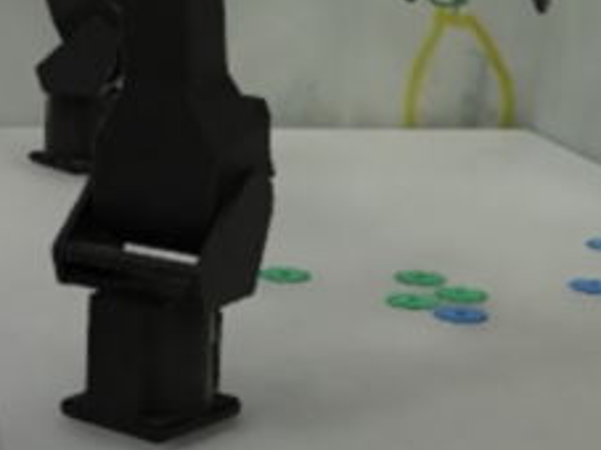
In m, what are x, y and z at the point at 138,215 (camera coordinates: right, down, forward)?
(-0.077, -0.004, 0.905)

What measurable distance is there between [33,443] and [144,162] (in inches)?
5.51

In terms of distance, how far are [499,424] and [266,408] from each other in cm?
11.6

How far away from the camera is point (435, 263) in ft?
4.183

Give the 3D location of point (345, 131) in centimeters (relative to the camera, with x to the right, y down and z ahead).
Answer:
(4.2, -8.7, 176.0)

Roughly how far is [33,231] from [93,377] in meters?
0.410

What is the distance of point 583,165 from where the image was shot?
1.656m

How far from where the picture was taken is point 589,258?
51.76 inches

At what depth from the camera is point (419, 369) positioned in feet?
3.402

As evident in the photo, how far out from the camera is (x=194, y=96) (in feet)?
2.889

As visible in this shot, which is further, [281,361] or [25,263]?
[25,263]

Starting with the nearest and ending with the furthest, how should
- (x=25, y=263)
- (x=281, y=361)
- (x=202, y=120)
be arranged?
(x=202, y=120) → (x=281, y=361) → (x=25, y=263)

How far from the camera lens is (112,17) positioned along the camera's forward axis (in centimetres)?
146.0

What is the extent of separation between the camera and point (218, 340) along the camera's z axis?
0.936 m

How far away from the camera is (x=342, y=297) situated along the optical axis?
46.25 inches

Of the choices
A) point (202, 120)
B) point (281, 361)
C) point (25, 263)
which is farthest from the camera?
point (25, 263)

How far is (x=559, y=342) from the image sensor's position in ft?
3.620

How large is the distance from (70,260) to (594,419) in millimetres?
277

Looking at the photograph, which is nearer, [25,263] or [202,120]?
[202,120]

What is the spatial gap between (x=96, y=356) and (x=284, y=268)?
34.8cm

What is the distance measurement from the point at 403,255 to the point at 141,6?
456 mm

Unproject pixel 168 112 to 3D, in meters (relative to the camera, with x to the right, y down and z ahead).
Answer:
(-0.062, -0.052, 0.886)
